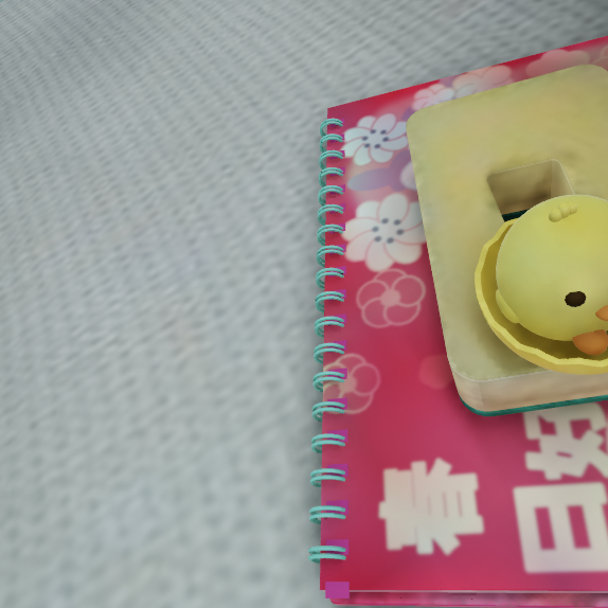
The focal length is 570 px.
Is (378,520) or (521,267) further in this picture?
(378,520)

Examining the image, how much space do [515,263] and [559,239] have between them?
0.43 inches

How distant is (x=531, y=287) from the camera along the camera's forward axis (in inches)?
5.07

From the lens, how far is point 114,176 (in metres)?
0.323

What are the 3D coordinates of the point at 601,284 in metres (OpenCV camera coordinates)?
(0.065, -0.005, 0.123)

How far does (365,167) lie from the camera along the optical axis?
24.2 cm

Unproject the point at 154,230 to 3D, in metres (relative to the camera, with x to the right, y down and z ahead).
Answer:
(-0.077, -0.038, 0.287)

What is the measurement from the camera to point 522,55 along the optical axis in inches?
10.42

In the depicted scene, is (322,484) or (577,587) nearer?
(577,587)

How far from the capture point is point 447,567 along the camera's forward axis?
156 millimetres

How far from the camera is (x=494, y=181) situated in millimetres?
188

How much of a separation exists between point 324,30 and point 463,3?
81mm

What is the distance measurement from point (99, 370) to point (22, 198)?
15.5 centimetres

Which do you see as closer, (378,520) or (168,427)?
(378,520)

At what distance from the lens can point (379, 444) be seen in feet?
0.588

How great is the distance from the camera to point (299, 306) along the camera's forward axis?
233 mm

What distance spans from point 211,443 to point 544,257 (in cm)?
13.9

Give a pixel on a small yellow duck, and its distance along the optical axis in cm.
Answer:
(575,262), 12.2 cm
